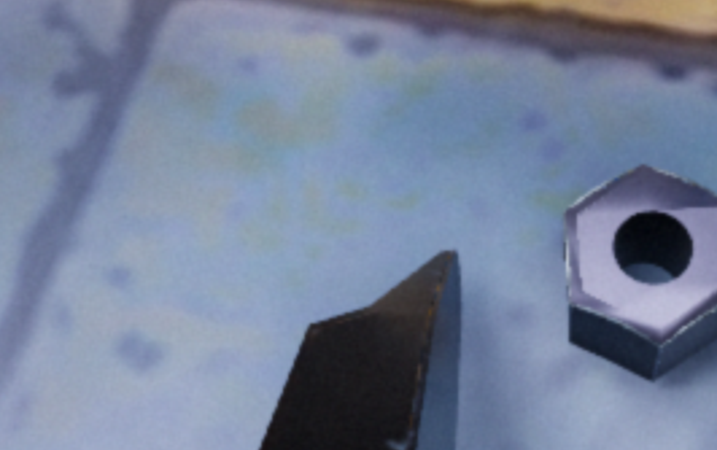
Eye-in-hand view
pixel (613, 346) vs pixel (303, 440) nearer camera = Pixel (303, 440).
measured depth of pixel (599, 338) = 12.6 centimeters.
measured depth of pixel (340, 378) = 9.1 centimeters.
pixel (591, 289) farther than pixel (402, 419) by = 3.6 centimeters.
